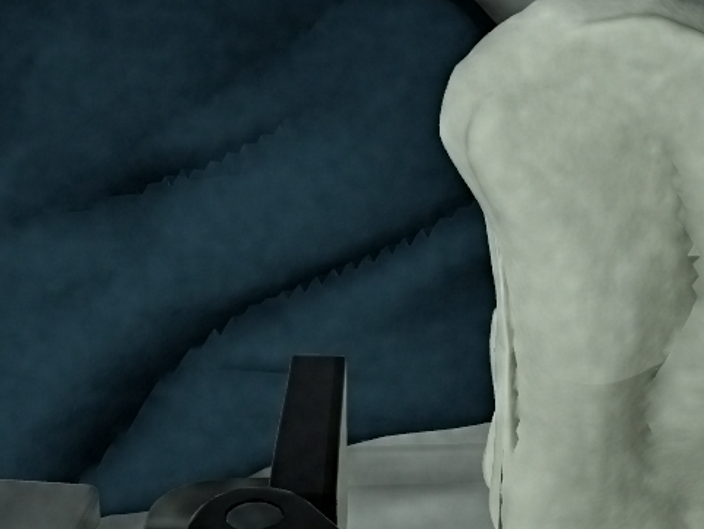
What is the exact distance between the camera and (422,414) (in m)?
0.32

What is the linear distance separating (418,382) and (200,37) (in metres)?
0.10

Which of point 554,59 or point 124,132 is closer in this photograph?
point 554,59

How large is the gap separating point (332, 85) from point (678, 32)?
7.8 centimetres

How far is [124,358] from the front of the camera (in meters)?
0.30

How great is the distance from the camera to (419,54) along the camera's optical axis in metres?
0.28

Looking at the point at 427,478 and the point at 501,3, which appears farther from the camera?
the point at 427,478

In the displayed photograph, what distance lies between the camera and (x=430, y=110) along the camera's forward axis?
11.07 inches

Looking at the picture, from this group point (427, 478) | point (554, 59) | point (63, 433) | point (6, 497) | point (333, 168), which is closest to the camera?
point (6, 497)

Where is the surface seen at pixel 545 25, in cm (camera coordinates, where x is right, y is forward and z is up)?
(3.8, 25.1, 4.7)

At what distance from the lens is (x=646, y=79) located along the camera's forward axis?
24.9 centimetres

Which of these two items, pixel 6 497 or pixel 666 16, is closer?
pixel 6 497

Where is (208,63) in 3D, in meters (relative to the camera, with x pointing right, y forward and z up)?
(-0.031, 0.282, 0.044)

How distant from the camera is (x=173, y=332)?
302 mm

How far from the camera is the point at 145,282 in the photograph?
29.3cm

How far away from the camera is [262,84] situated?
0.942 feet

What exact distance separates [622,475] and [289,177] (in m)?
0.10

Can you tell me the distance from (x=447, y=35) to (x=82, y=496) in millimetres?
184

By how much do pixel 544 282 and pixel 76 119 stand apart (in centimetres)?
10.8

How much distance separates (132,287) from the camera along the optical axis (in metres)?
0.29

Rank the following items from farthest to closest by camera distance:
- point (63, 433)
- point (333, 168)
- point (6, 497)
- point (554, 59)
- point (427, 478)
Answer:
1. point (427, 478)
2. point (63, 433)
3. point (333, 168)
4. point (554, 59)
5. point (6, 497)

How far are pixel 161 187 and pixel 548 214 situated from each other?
98mm

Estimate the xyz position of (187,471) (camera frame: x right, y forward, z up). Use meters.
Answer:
(-0.040, 0.323, -0.051)
